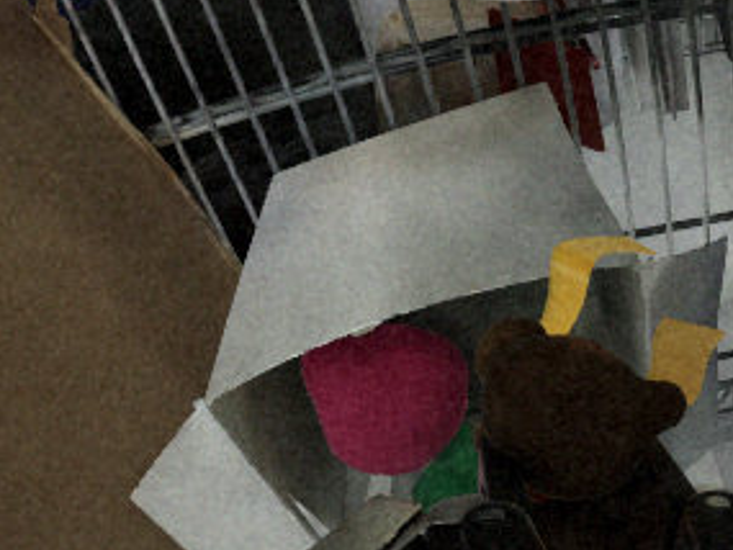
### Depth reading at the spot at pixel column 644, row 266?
approximately 19.3 cm

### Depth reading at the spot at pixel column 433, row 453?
approximately 26.8 cm

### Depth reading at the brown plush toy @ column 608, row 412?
approximately 13.1 cm

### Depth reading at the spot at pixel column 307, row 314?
approximately 23.3 cm

